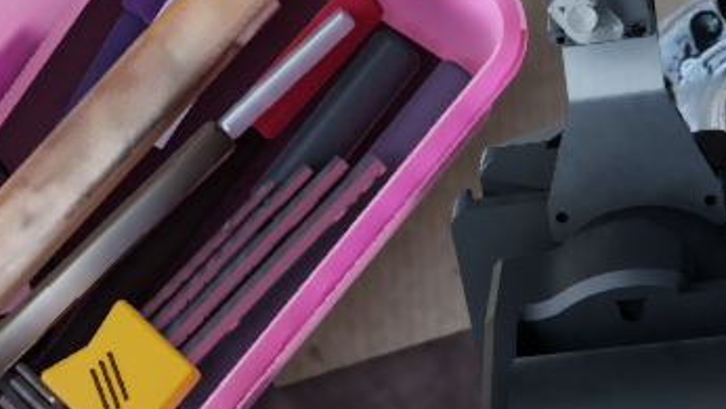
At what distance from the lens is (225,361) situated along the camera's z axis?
1099 mm

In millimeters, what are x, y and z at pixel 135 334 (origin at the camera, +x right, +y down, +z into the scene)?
(-95, 54, 1085)

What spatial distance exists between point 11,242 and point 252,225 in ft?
0.334

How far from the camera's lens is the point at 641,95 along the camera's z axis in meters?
0.672

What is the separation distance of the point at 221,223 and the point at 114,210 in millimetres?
48

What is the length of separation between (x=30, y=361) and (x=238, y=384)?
0.500ft

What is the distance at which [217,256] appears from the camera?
3.586 feet

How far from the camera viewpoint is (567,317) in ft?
2.143

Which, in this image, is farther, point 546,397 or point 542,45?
point 542,45

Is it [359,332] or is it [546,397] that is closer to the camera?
[546,397]

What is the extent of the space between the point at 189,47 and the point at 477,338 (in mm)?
411

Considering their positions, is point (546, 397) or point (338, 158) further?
point (338, 158)

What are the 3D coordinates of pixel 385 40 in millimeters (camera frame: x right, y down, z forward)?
(9, -70, 1115)

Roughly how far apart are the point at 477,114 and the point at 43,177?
7.76 inches

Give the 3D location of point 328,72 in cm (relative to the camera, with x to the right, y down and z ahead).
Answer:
(-1.5, -5.7, 112.3)

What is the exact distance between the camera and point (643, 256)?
65.2cm

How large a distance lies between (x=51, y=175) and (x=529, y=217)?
0.438m

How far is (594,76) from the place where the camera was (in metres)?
0.674

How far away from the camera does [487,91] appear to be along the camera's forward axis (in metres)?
1.023

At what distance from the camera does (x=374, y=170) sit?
109.2cm

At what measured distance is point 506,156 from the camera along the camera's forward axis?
0.719m
